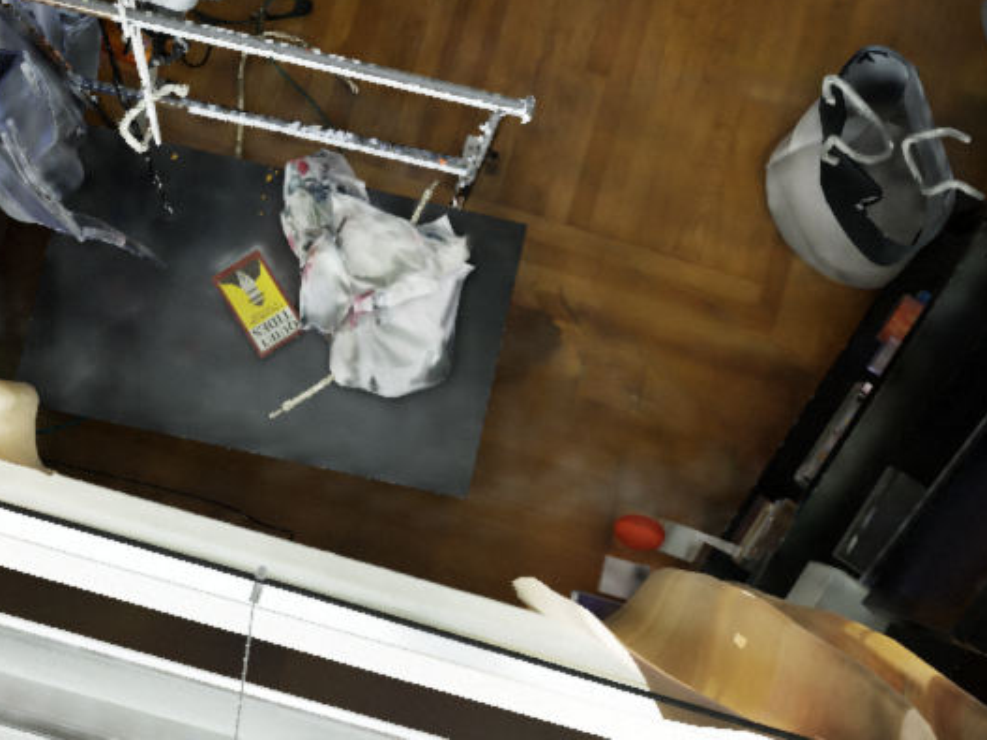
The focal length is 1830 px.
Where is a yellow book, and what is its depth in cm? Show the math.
Location: (250, 289)
Opposite edges: (234, 264), (284, 343)
Span in pixels = √((284 − 234)² + (343 − 264)²) = 93 px
Physical span ≈ 18.3 cm
Distance = focal length × physical span / span in pixels = 1830 × 18.3 / 93 = 360.1 cm
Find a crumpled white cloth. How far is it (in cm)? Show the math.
Location: (396, 347)
Opposite edges: (297, 258), (458, 298)
Span in pixels = √((458 − 297)² + (298 − 258)²) = 166 px
Physical span ≈ 32.2 cm
Distance = focal length × physical span / span in pixels = 1830 × 32.2 / 166 = 355.0 cm
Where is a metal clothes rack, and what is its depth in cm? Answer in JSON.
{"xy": [504, 103], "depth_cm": 243.0}
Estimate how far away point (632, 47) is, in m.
4.13
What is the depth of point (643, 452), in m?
4.07
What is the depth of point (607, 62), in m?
4.12
